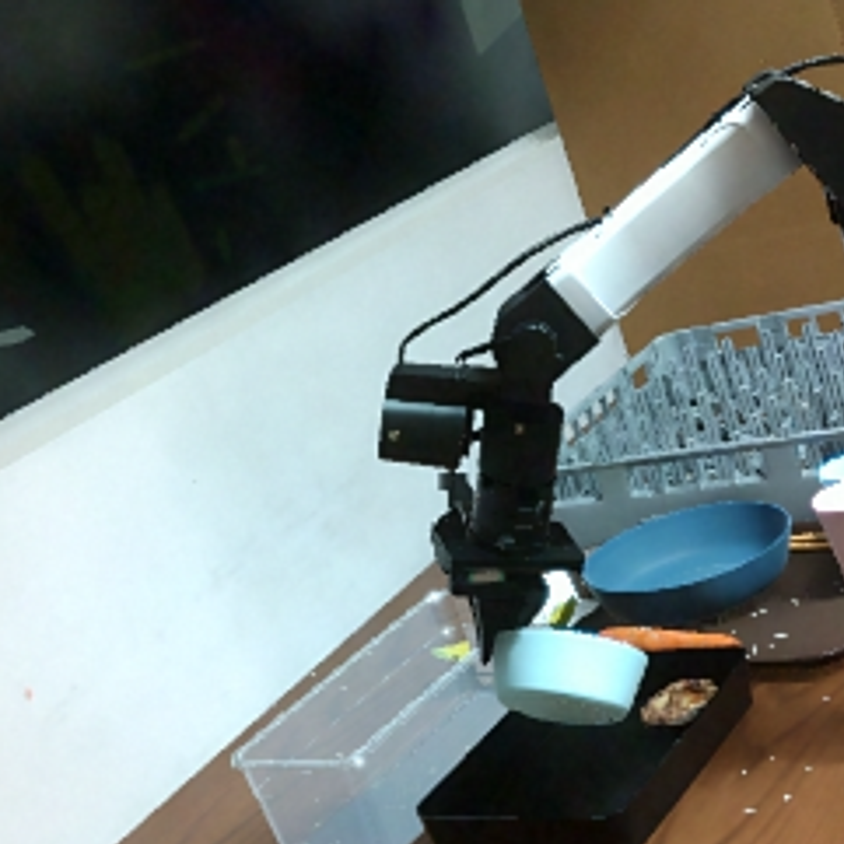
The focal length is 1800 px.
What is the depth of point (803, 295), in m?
2.392
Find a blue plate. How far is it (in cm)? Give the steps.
Position in the image: (670, 555)
Edge pixels: (588, 591), (790, 540)
Size in the image = sqrt((790 - 588)^2 + (591 - 540)^2) = 208 px
Real size: about 18.9 cm
Distance from the camera = focal length * real size / size in the image = 1800 * 18.9 / 208 = 163.6 cm
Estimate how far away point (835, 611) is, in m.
1.574
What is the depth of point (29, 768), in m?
1.529
